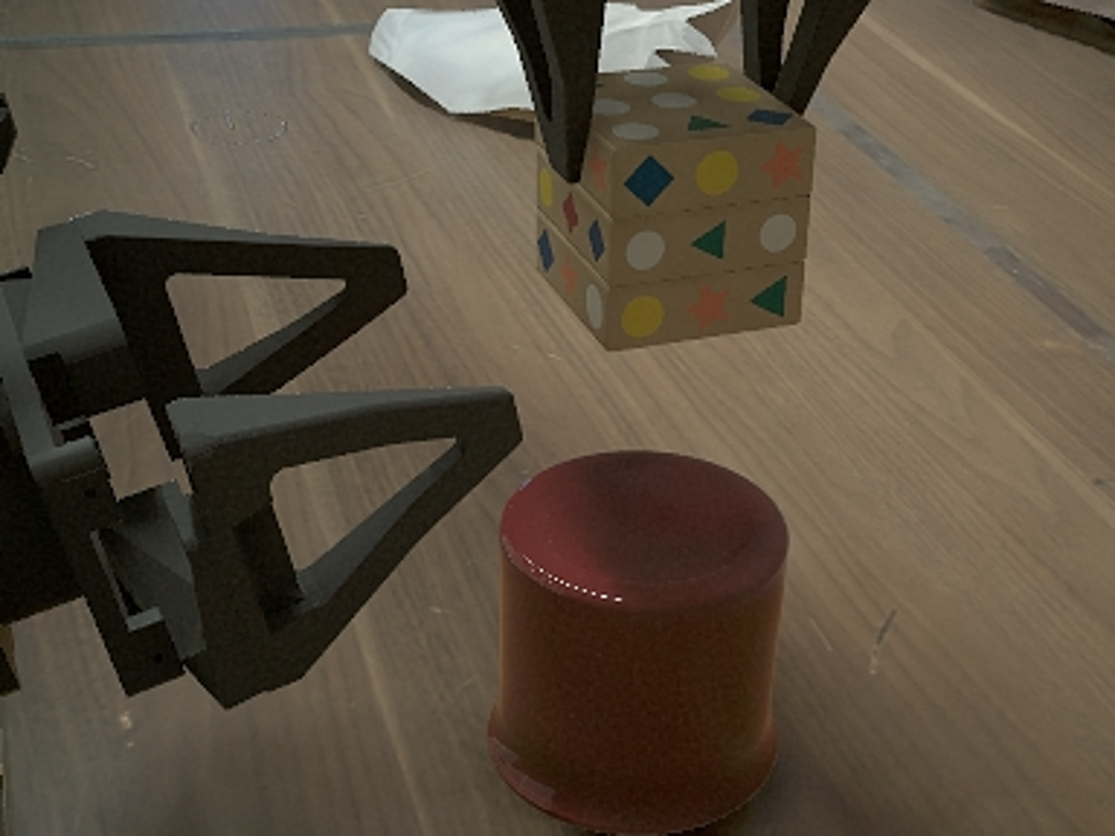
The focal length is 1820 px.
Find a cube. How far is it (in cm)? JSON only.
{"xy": [625, 256], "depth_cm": 46.0}
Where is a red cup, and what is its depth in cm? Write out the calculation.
Location: (660, 637)
Endpoints: (500, 635), (777, 650)
Size in the image = √((777 − 500)² + (650 − 635)²) = 277 px
True size ≈ 7.8 cm
Distance from the camera = focal length × true size / size in the image = 1820 × 7.8 / 277 = 51.2 cm
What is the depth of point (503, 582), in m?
0.510
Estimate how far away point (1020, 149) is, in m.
1.027
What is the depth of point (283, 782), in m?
0.527
